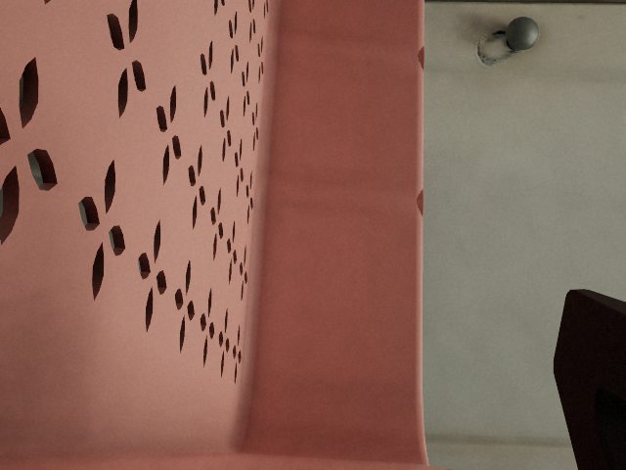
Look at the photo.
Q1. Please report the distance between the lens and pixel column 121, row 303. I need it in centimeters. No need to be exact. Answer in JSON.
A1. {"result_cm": 12}

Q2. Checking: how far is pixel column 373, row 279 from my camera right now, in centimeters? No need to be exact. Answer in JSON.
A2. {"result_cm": 29}

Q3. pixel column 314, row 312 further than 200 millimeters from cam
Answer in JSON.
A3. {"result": true}

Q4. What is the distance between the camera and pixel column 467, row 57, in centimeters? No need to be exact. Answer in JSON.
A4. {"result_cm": 73}

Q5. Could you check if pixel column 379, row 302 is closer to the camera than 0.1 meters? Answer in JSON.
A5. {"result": false}

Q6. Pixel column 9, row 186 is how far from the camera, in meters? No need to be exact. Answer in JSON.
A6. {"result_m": 0.08}

